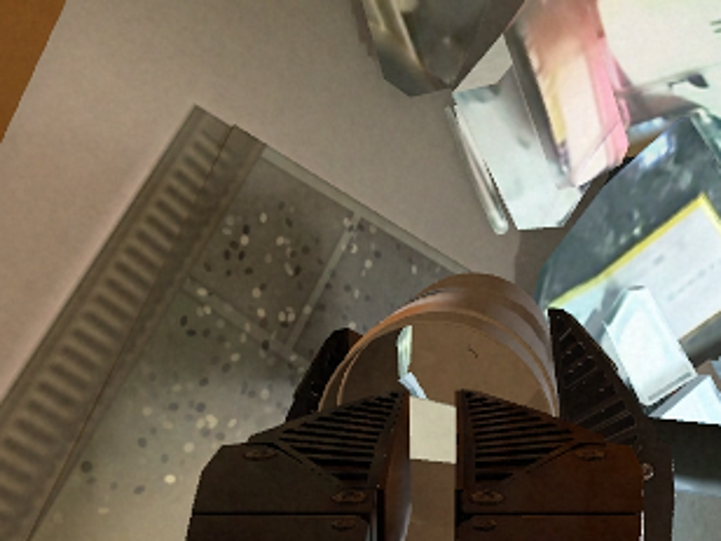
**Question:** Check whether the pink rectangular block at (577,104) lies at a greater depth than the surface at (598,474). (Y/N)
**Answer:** Y.

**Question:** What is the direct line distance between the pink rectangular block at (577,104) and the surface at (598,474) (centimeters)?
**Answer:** Around 29.2 cm.

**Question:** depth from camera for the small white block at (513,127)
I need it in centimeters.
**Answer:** Around 38.8 cm.

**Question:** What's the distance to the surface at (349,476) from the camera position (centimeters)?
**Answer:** Around 13.7 cm.

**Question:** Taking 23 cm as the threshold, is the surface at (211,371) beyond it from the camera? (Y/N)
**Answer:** Y.

